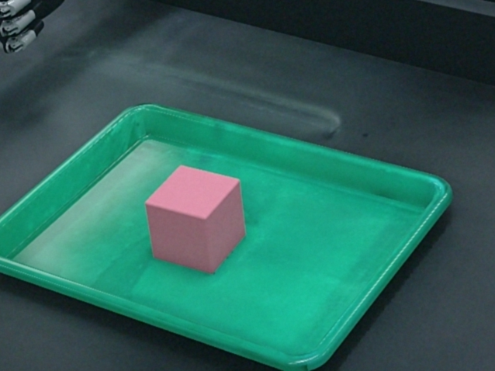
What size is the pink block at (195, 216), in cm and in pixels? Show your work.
Physical size ≈ 8.1 cm
Edge pixels: (183, 266), (207, 171)
Size in the image = √((207 − 183)² + (266 − 171)²) = 98 px
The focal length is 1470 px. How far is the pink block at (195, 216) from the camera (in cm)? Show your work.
Distance = focal length × physical size / size in the image = 1470 × 8.1 / 98 = 121.5 cm
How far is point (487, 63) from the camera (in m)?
1.427
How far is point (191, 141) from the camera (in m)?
1.387
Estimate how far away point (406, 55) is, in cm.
148.1
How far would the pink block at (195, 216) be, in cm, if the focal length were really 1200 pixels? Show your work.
Distance = focal length × physical size / size in the image = 1200 × 8.1 / 98 = 99.2 cm
